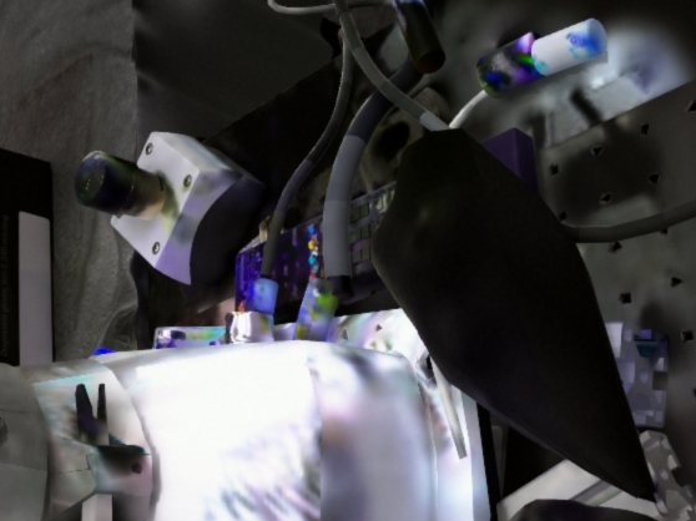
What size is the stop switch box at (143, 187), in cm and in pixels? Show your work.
Physical span ≈ 11.3 cm
Edges: (86, 157), (243, 239)
Span in the image = √((243 − 86)² + (239 − 157)²) = 177 px
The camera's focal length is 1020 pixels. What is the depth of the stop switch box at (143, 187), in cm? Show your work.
Depth = focal length × physical span / span in the image = 1020 × 11.3 / 177 = 65.1 cm
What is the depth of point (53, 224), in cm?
86.4
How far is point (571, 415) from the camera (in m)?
0.378
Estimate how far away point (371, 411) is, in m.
0.418
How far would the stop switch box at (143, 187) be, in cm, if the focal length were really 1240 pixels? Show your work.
Depth = focal length × physical span / span in the image = 1240 × 11.3 / 177 = 79.2 cm
